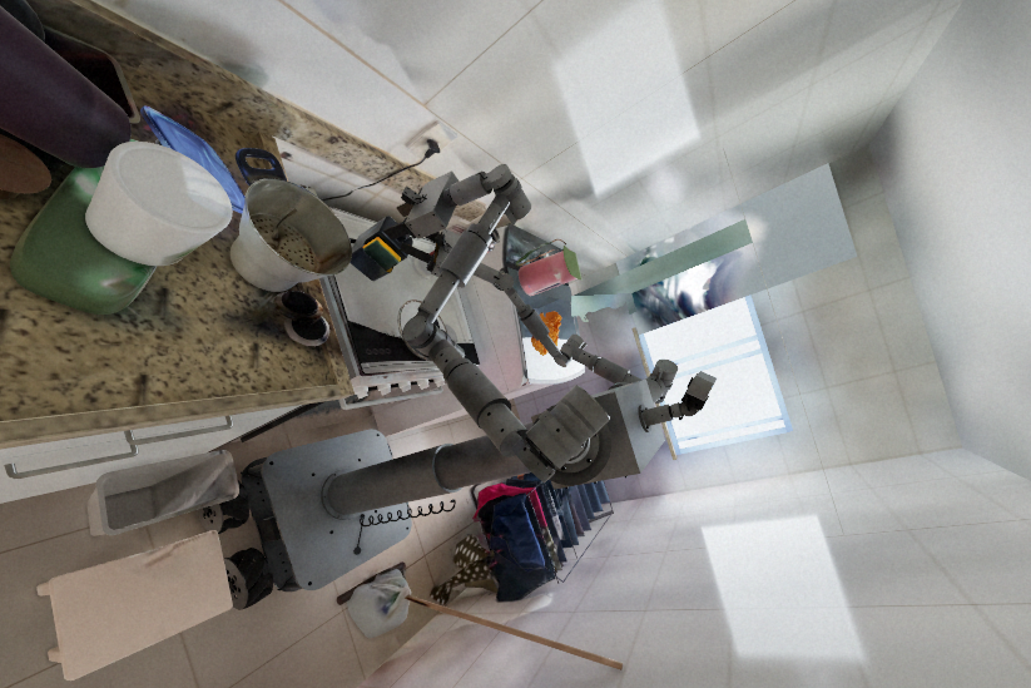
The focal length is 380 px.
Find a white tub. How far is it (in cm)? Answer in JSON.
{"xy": [139, 179], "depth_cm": 50.2}
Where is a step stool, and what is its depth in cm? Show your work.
Position in the image: (99, 600)
Opposite edges: (122, 557), (148, 646)
Size in the image = √((148 − 122)² + (646 − 557)²) = 93 px
Real size ≈ 22.7 cm
Distance from the camera = focal length × real size / size in the image = 380 × 22.7 / 93 = 92.8 cm
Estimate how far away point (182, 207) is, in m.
0.54
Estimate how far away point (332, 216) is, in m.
0.78
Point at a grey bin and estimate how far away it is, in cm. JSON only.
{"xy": [130, 491], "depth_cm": 118.9}
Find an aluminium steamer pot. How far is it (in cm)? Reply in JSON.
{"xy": [331, 257], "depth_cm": 79.8}
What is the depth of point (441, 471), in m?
1.14
